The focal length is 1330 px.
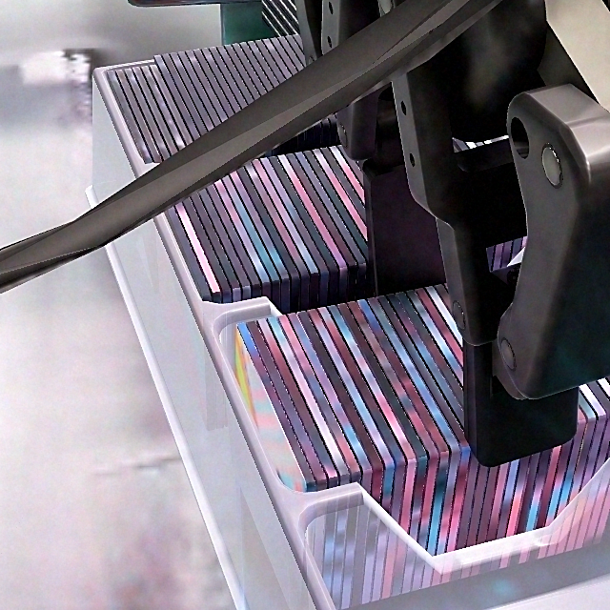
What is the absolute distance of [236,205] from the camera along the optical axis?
322 mm

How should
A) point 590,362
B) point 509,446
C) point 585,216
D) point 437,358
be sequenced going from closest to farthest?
1. point 585,216
2. point 590,362
3. point 509,446
4. point 437,358

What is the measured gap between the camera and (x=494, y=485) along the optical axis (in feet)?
0.897

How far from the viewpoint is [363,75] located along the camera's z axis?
0.536ft

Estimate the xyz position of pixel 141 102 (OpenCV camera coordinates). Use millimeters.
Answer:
(-45, -55, 362)

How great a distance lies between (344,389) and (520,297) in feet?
0.258

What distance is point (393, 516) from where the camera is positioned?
0.883 feet

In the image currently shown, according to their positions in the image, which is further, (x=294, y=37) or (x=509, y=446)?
(x=294, y=37)

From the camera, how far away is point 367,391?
0.273 m

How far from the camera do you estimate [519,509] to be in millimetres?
282

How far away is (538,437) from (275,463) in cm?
5.4

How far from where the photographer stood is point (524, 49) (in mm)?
187

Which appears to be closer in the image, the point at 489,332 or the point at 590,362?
the point at 590,362

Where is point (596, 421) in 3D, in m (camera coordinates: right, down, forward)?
(0.060, 0.024, 0.272)

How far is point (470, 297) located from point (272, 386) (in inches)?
2.46

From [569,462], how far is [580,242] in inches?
4.33

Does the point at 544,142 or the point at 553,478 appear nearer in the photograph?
the point at 544,142

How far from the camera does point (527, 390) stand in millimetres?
211

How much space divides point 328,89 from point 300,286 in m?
0.141

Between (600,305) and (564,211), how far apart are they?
0.023 metres

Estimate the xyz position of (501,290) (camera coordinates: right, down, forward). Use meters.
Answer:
(0.034, -0.003, 0.226)

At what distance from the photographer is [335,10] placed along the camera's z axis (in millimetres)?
239

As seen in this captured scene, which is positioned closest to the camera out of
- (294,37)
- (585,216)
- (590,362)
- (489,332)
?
(585,216)
